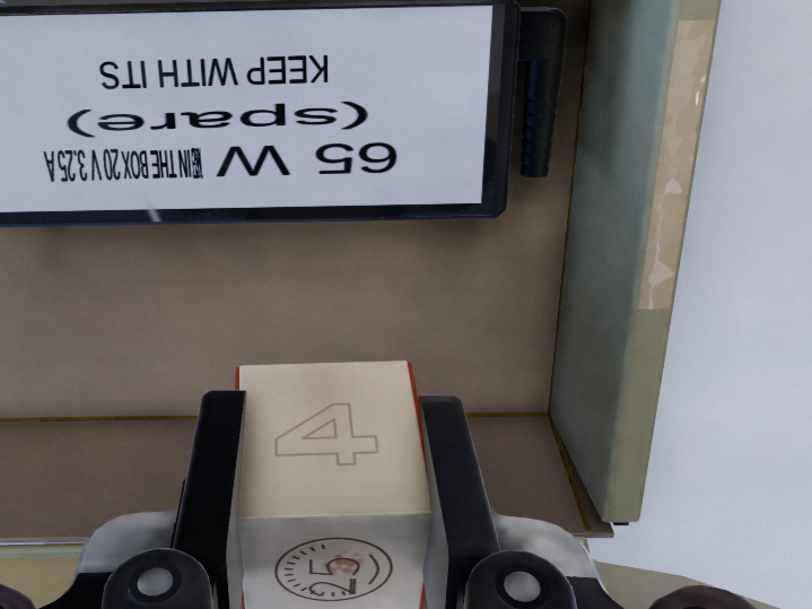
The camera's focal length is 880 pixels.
- shift to point the jaws at the power adapter near (369, 89) (metres; count right and up as positive): [+0.01, +0.05]
- the power adapter near (369, 89) distance along gripper axis (metres): 0.05
